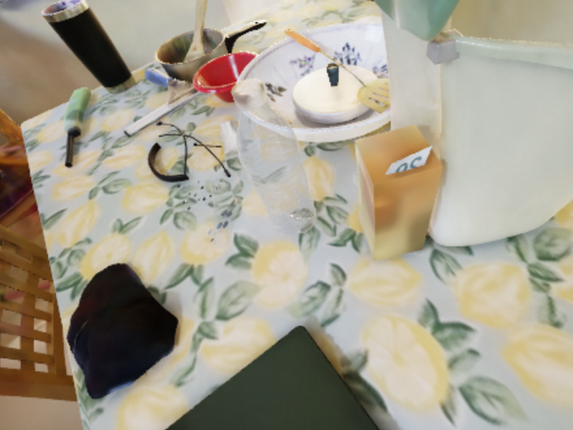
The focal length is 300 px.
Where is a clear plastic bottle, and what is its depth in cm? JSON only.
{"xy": [262, 142], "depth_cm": 27.3}
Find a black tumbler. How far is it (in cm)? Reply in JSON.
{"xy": [85, 30], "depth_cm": 61.2}
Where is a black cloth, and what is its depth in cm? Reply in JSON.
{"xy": [117, 352], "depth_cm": 30.9}
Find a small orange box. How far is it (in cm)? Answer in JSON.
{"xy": [399, 184], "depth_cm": 25.7}
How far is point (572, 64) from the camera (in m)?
0.166
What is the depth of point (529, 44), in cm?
16.6
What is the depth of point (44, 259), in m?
0.723
